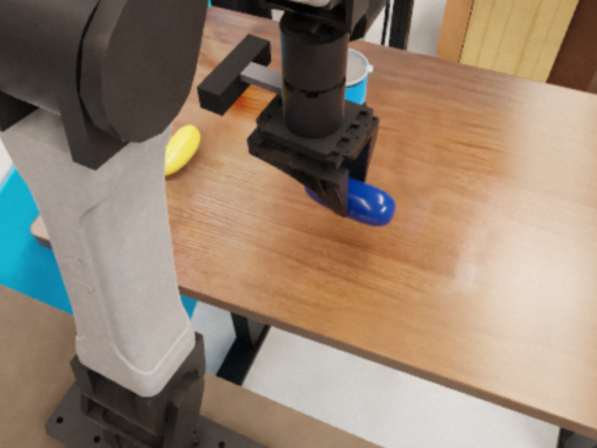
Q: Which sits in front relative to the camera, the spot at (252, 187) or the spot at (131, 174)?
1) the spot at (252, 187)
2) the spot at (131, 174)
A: 2) the spot at (131, 174)
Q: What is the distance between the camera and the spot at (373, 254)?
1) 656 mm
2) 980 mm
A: 1) 656 mm
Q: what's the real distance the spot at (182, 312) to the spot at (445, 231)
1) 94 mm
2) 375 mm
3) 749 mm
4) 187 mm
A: 2) 375 mm
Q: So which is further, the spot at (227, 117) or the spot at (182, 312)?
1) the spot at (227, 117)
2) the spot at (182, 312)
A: 1) the spot at (227, 117)
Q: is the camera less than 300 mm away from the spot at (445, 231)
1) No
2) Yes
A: 1) No
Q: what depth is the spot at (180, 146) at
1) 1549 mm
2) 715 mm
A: 2) 715 mm
